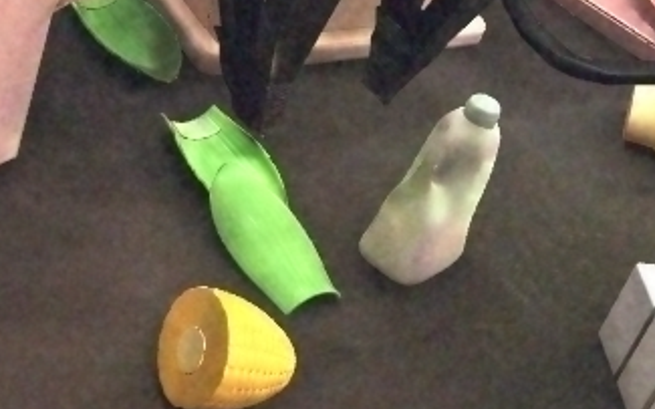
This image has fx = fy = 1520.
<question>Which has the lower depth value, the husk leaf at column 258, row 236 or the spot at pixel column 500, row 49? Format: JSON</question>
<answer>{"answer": "husk leaf at column 258, row 236"}</answer>
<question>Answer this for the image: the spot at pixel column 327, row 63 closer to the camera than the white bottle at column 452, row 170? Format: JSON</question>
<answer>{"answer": false}</answer>
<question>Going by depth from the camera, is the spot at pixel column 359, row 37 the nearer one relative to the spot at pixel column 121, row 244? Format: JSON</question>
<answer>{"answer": false}</answer>
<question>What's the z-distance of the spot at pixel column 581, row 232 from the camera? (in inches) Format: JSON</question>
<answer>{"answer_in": 24}</answer>
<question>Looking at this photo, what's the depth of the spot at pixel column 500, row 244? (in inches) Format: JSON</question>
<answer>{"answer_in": 23}</answer>
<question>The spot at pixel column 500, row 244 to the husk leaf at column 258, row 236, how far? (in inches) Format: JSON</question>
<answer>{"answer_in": 4}</answer>
